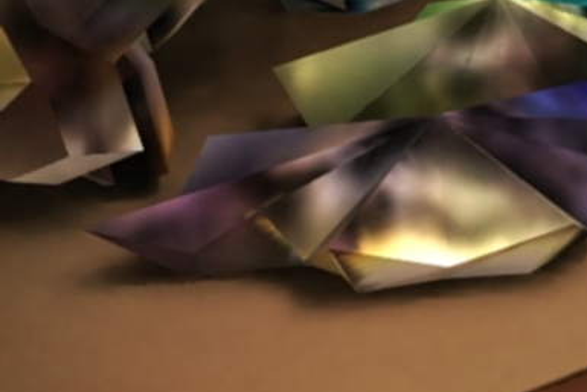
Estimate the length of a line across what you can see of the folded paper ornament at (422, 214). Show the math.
Actual size ≈ 2.4 cm
Opposite edges: (408, 117), (432, 280)
Size in the image = sqrt((432 - 408)^2 + (280 - 117)^2) = 165 px
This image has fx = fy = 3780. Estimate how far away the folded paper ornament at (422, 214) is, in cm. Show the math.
Distance = focal length * actual size / size in the image = 3780 * 2.4 / 165 = 55.0 cm
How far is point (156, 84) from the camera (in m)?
0.562
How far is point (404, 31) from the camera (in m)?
0.577
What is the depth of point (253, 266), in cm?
54.9
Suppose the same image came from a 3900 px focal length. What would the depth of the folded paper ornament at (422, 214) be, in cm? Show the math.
Distance = focal length * actual size / size in the image = 3900 * 2.4 / 165 = 56.7 cm
